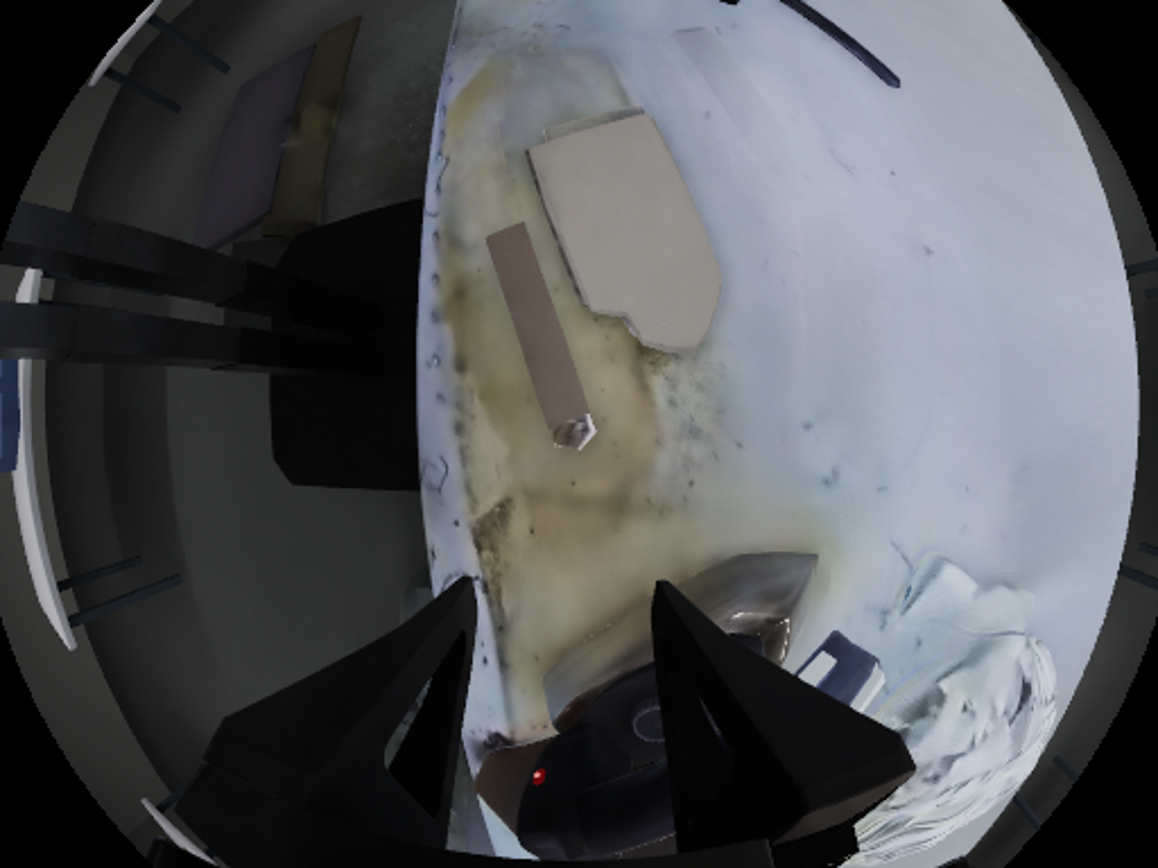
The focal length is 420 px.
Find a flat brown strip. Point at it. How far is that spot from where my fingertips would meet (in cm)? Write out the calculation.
Where the fingertips would meet: at (564, 597), depth: about 10.7 cm
Flat brown strip: at (521, 285), depth: about 22.4 cm
Forward = object depth - fingertip depth = 22.4 - 10.7 = 11.7 cm
Right of the fingertips: about -2.8 cm
Down from the fingertips: about -12.7 cm
Total distance = sqrt(forward^2 + right^2 + down^2) = sqrt(11.7^2 + (-2.8)^2 + (-12.7)^2) = 17.5 cm
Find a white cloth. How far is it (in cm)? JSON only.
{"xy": [989, 611], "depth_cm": 18.4}
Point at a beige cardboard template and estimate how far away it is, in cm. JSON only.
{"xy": [614, 249], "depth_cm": 21.3}
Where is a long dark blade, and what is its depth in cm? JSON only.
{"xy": [880, 71], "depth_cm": 17.6}
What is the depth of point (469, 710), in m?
0.252
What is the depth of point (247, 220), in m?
1.030
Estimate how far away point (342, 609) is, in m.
1.111
